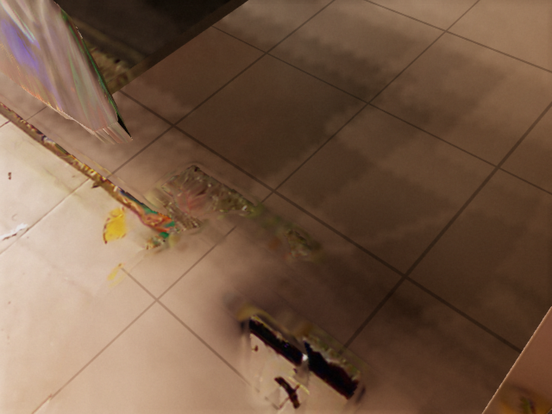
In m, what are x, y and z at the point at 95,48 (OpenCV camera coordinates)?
(-0.231, -0.202, 0.704)

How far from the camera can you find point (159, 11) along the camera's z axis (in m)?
0.739

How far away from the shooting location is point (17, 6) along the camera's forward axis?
554 millimetres

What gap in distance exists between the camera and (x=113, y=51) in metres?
0.697

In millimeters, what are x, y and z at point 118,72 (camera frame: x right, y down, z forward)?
(-192, -164, 671)

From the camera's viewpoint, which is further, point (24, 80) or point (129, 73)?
point (24, 80)

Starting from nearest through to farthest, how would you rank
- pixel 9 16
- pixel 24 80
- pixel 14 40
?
pixel 9 16, pixel 14 40, pixel 24 80

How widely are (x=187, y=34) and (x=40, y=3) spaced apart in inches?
9.10

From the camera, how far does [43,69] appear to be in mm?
639

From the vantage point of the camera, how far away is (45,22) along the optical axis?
0.532 meters

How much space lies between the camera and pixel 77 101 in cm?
63.5

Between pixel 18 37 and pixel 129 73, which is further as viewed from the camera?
pixel 129 73

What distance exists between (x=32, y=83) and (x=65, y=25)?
24.5 cm

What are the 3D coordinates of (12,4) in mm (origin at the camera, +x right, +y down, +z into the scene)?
(-267, -205, 559)

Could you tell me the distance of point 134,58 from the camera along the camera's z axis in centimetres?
68.4

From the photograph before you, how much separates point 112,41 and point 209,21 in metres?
0.128

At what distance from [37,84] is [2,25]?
0.093m

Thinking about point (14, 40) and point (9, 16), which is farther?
point (14, 40)

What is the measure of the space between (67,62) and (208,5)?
9.57 inches

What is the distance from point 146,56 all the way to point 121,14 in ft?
0.353

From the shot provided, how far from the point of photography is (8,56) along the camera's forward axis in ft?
2.258

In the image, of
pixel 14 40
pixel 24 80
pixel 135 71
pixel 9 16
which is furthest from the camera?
pixel 24 80

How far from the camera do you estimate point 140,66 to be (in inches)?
26.87
